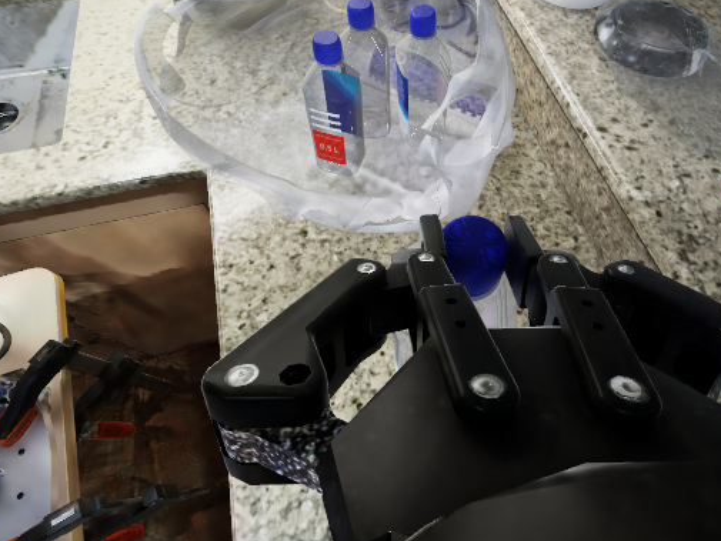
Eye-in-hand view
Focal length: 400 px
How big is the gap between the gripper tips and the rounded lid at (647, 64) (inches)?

17.7

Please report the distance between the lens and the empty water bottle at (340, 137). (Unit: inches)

19.1

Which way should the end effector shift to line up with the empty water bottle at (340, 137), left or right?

left

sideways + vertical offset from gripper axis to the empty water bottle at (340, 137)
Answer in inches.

left: 4.1, then down: 1.1

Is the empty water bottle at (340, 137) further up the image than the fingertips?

yes

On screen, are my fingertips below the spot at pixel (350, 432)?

no

